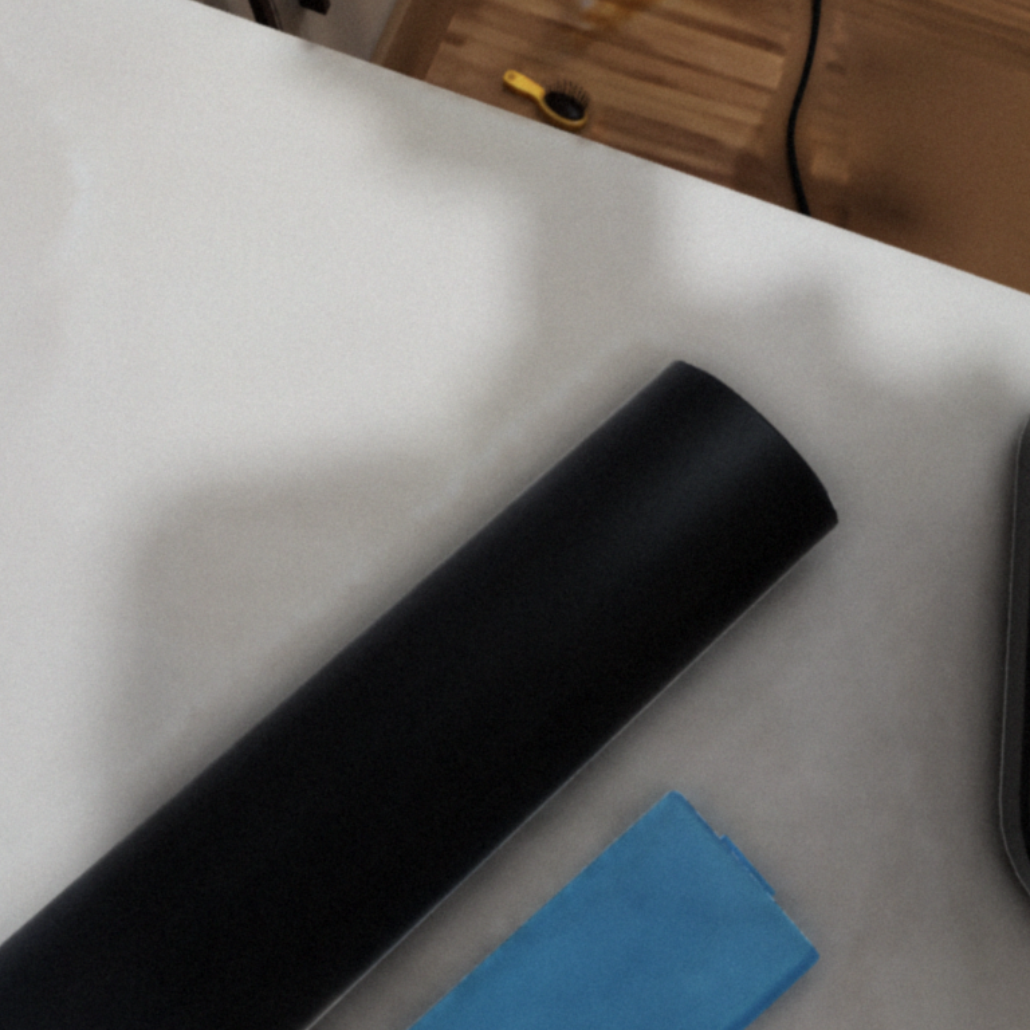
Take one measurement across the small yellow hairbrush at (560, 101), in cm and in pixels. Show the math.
Real span ≈ 11.3 cm
Endpoints: (512, 69), (587, 119)
Apparent span = sqrt((587 - 512)^2 + (119 - 69)^2) = 90 px
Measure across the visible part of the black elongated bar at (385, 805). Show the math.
Real span ≈ 3.8 cm
Endpoints: (283, 698), (460, 885)
Apparent span = sqrt((460 - 283)^2 + (885 - 698)^2) = 257 px
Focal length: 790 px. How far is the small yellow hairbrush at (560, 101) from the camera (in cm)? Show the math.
Distance from the camera = focal length * real span / apparent span = 790 * 11.3 / 90 = 99.2 cm
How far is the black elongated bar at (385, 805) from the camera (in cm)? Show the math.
Distance from the camera = focal length * real span / apparent span = 790 * 3.8 / 257 = 11.7 cm
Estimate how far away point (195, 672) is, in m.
0.13
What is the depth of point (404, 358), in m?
0.14
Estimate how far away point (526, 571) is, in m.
0.12
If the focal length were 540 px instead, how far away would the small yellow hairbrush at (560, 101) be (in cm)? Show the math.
Distance from the camera = focal length * real span / apparent span = 540 * 11.3 / 90 = 67.8 cm
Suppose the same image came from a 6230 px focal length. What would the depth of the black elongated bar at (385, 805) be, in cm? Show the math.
Distance from the camera = focal length * real span / apparent span = 6230 * 3.8 / 257 = 92.1 cm
